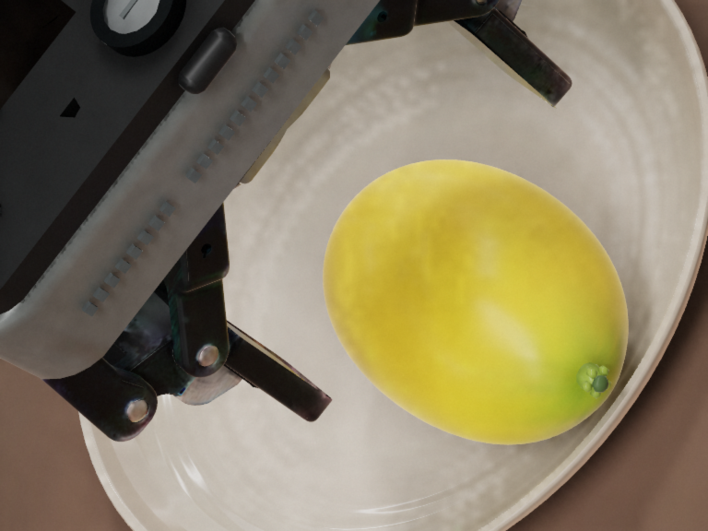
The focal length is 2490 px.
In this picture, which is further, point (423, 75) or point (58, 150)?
point (423, 75)

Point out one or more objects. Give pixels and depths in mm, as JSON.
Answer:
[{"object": "yellow lemon", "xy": [538, 305], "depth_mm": 572}]

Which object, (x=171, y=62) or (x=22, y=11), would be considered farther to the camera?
(x=22, y=11)

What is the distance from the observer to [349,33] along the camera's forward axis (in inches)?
16.63

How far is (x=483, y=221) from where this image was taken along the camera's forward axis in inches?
22.94

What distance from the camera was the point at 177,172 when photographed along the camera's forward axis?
16.23 inches

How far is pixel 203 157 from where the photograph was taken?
0.412 metres

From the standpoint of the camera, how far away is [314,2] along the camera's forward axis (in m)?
0.412

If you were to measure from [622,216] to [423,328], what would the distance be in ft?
0.279

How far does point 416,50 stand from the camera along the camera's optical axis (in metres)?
0.706

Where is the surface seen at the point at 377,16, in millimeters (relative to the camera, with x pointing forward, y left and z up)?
(518, -5, 52)

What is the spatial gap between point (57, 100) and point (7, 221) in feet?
0.071

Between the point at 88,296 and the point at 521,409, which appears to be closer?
the point at 88,296

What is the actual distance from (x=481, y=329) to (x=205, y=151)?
17.1 cm

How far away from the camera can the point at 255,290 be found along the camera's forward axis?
2.311 feet

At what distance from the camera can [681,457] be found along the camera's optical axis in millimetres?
604

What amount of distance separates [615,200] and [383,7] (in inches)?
5.70

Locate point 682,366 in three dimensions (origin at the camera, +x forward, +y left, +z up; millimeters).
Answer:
(616, -81, -25)
